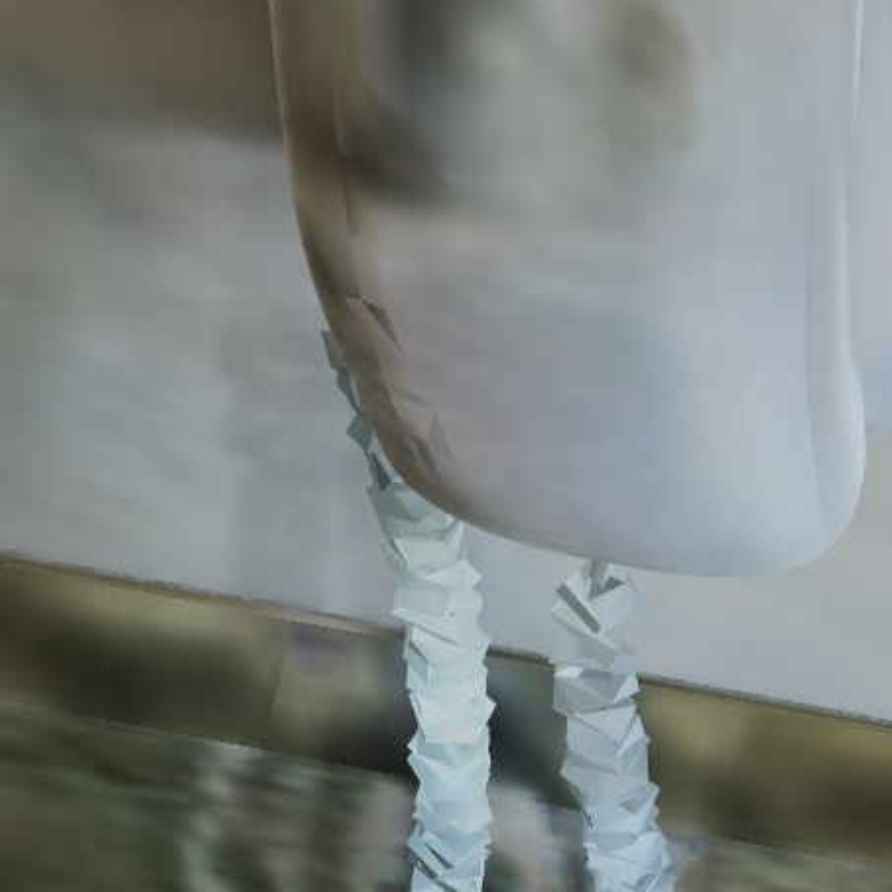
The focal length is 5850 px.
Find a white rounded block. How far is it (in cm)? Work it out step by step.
Pixel: (499, 144)
Opposite edges: (287, 167), (852, 167)
Span in the image = 852 - 287 = 565 px
Real span ~ 5.7 cm
Depth = focal length * real span / span in the image = 5850 * 5.7 / 565 = 59.0 cm
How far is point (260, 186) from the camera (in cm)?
74.0
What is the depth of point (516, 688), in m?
0.872
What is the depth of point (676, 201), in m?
0.562
